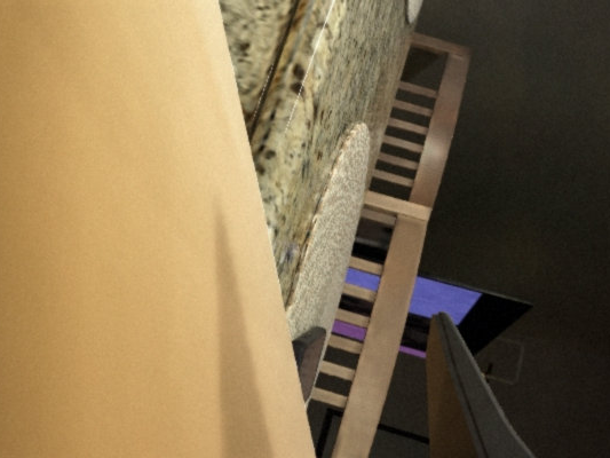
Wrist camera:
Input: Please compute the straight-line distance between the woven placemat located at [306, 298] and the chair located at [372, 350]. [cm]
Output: The actual distance between the woven placemat located at [306, 298] and the chair located at [372, 350] is close to 55.6 cm.
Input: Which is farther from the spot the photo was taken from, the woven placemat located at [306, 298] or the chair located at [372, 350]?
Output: Seen from the camera, of the woven placemat located at [306, 298] and the chair located at [372, 350] the further one is the chair.
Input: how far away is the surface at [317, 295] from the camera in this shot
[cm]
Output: The camera is separated from the surface at [317, 295] by 66.1 cm.
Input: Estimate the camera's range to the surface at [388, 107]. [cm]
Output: The surface at [388, 107] sits 91.7 cm from the camera.
